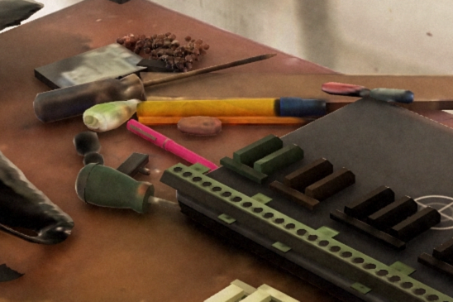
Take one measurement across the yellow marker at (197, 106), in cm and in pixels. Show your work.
Physical size ~ 13.0 cm
Endpoints: (136, 107), (281, 106)
Apparent size = sqrt((281 - 136)**2 + (107 - 106)**2) = 145 px
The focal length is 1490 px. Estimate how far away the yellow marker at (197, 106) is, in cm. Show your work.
Distance from the camera = focal length * physical size / apparent size = 1490 * 13.0 / 145 = 133.6 cm
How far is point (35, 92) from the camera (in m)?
1.411
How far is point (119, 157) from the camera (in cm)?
129.5
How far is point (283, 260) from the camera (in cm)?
112.1
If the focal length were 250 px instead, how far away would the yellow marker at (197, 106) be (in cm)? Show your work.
Distance from the camera = focal length * physical size / apparent size = 250 * 13.0 / 145 = 22.4 cm
